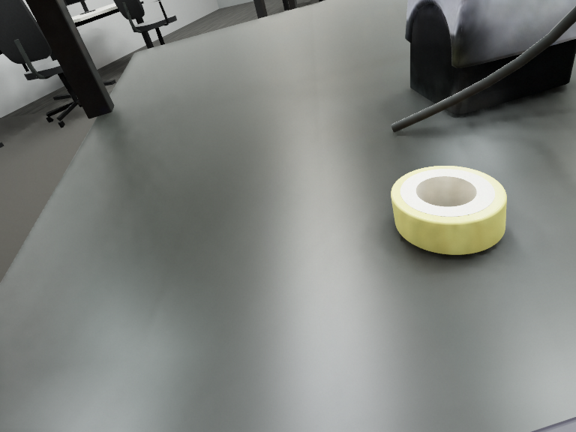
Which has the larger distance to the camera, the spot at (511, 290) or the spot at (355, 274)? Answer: The spot at (355, 274).
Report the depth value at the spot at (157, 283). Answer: Around 0.176 m.
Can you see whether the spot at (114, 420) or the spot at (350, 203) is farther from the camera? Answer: The spot at (350, 203).
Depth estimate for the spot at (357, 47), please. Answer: Around 0.418 m.
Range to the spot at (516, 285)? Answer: Around 0.135 m.
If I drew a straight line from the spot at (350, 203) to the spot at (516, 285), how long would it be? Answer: Around 0.080 m.
